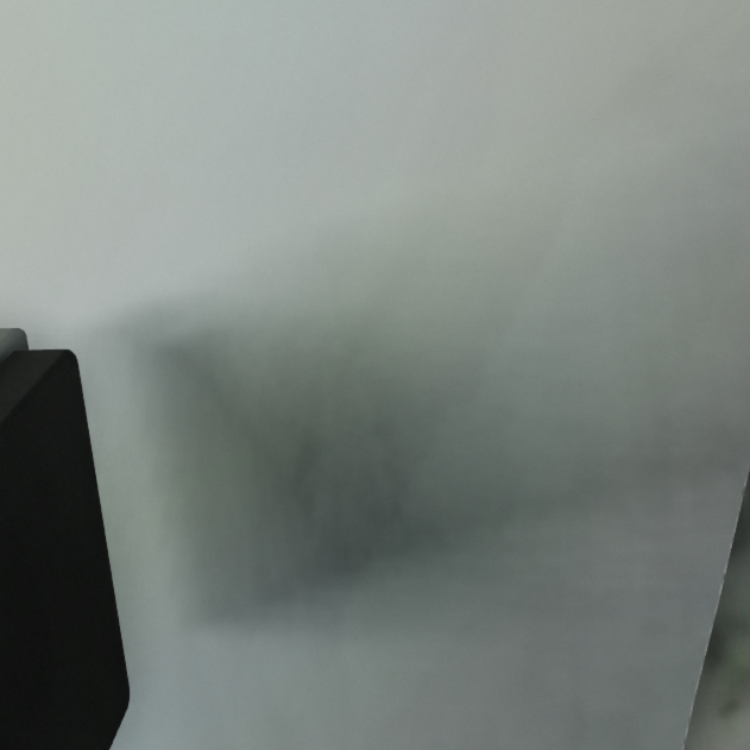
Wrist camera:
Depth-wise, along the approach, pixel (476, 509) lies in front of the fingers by 16mm.
